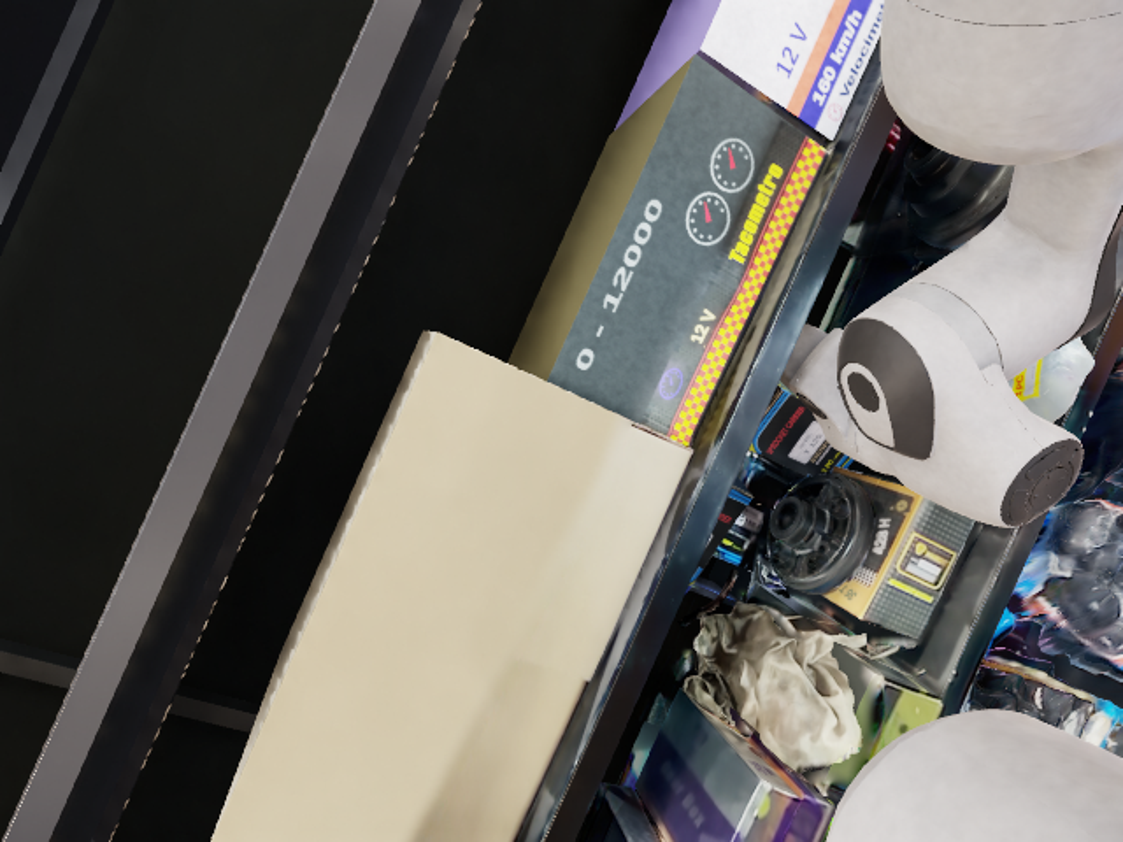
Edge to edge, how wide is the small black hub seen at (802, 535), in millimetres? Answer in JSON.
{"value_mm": 95}
